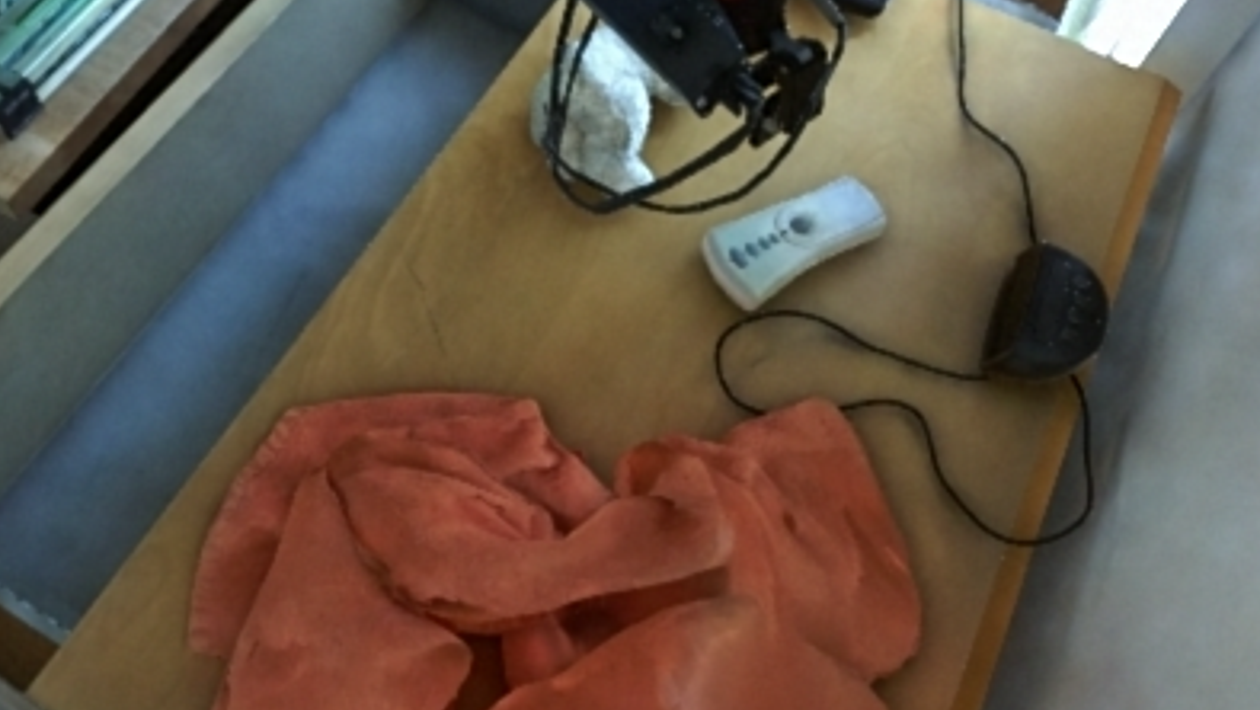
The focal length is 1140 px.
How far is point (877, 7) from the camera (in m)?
0.920
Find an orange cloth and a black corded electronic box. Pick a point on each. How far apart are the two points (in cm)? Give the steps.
Orange cloth: at (346, 590), depth ≈ 59.7 cm
Black corded electronic box: at (1063, 318), depth ≈ 75.2 cm
Difference across the image ≈ 46.3 cm
Depth difference = 75.2 - 59.7 = 15.5 cm
Total distance = sqrt(difference across the image^2 + depth difference^2) = sqrt(46.3^2 + 15.5^2) = 48.8 cm
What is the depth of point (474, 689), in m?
0.654
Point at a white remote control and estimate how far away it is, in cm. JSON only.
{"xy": [833, 212], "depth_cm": 80.1}
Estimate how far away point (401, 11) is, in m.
1.205
